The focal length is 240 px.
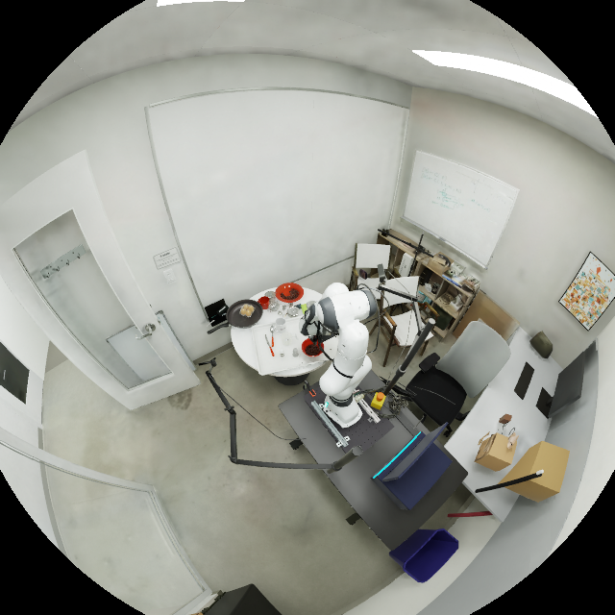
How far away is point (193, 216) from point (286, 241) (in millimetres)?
902

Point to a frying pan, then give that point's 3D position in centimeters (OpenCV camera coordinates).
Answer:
(254, 320), at (-43.4, 10.6, 191.6)

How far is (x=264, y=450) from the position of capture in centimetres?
182.8

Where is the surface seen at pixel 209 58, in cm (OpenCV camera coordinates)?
(-58.8, -150.3, 78.5)

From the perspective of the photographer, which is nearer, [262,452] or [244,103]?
[244,103]

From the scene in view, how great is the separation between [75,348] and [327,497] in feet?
7.645

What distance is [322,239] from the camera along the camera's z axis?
93.88 inches

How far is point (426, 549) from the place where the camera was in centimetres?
103.8

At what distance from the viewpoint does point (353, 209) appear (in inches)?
93.07

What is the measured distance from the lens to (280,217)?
1921 mm

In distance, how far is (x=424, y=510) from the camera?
31.42 inches

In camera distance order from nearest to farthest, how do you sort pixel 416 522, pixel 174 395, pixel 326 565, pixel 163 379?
pixel 416 522
pixel 326 565
pixel 163 379
pixel 174 395

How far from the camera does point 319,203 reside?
6.761 ft

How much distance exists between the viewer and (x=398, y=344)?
6.921 ft

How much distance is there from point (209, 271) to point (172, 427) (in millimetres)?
1563

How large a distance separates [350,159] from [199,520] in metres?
3.486

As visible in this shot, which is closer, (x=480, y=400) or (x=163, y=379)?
(x=480, y=400)

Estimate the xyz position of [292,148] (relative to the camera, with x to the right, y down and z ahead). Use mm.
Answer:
(-114, -1220, 1555)
